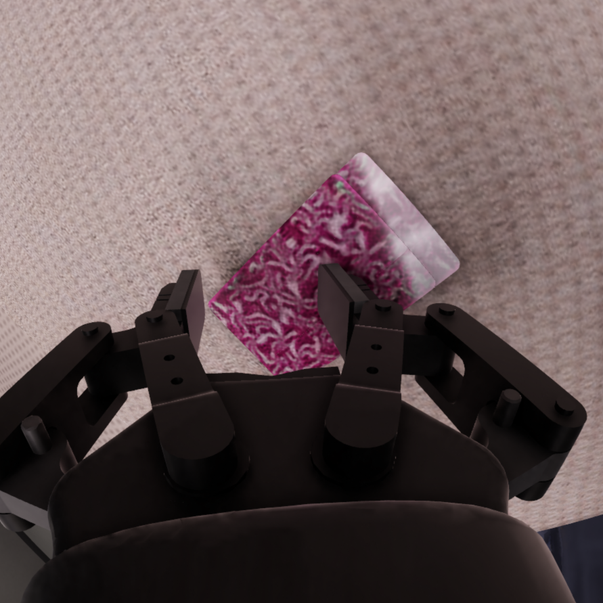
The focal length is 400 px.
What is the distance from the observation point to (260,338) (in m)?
0.18

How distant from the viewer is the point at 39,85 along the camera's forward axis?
0.16 metres

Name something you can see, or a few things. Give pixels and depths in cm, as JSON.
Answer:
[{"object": "pink card", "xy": [364, 179], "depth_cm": 14.1}]

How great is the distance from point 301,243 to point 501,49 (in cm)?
10.7

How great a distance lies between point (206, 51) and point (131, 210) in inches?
3.36

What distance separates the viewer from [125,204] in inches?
7.07

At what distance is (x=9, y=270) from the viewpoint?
0.23 meters

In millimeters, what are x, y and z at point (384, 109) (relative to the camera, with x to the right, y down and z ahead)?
(31, -68, 131)

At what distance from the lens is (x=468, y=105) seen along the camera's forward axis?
12.2 centimetres

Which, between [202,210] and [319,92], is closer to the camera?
[319,92]

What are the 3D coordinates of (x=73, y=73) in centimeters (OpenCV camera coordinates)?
(-11.1, -11.7, 15.6)

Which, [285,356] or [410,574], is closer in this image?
[410,574]

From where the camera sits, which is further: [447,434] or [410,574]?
[447,434]

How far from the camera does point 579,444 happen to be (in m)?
0.16

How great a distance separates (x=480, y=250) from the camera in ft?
0.47

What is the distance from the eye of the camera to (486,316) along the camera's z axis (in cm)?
15.2

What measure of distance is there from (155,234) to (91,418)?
10.9 cm

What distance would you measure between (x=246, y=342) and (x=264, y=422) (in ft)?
0.37
